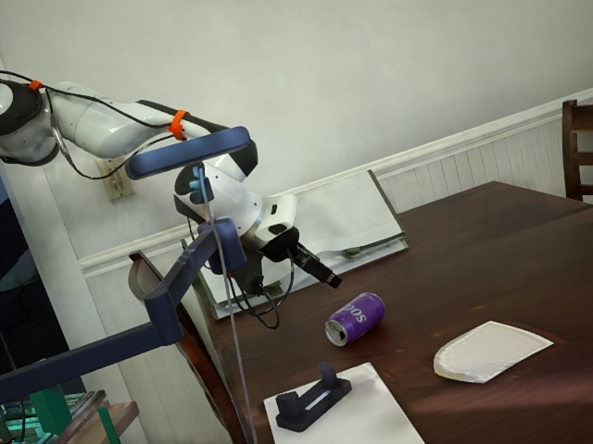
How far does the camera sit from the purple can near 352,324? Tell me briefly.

Roughly 1.32 meters.

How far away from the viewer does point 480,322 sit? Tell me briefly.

I'd estimate 1.28 meters.

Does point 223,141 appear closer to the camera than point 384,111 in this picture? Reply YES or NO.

YES

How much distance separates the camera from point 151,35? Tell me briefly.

Looks like 1.88 meters.

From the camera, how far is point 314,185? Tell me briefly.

Its depth is about 2.05 meters.

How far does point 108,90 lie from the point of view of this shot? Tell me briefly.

Point 108,90 sits about 1.88 meters away.

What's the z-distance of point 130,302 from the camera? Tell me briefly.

About 1.99 meters from the camera.

